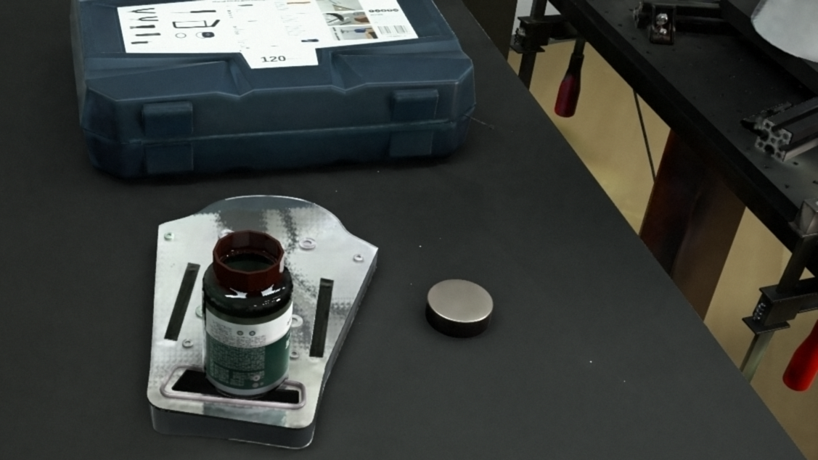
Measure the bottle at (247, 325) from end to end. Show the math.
True span ≈ 12.2 cm
Endpoints: (247, 230), (247, 398)
Apparent span = 398 − 230 = 168 px
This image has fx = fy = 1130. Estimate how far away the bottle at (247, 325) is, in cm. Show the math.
Distance = focal length × true span ÷ apparent span = 1130 × 12.2 ÷ 168 = 82.1 cm
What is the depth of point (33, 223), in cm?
99.3
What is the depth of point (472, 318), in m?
0.912
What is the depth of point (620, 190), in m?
2.433
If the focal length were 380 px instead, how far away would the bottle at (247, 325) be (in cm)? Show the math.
Distance = focal length × true span ÷ apparent span = 380 × 12.2 ÷ 168 = 27.6 cm
